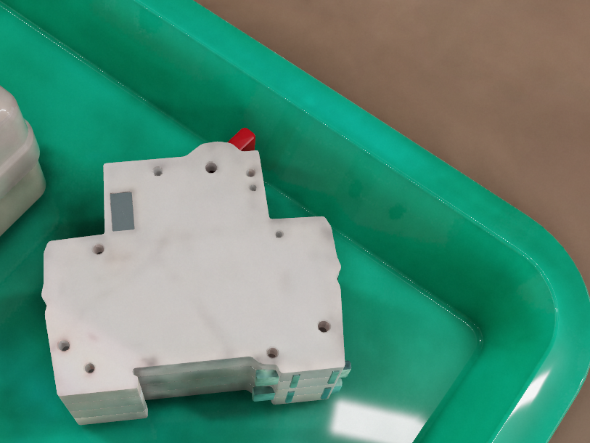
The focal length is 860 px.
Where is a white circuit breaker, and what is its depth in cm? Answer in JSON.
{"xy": [236, 310], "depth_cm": 22.7}
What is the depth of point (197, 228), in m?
0.235
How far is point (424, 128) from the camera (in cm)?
29.3
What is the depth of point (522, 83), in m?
0.300
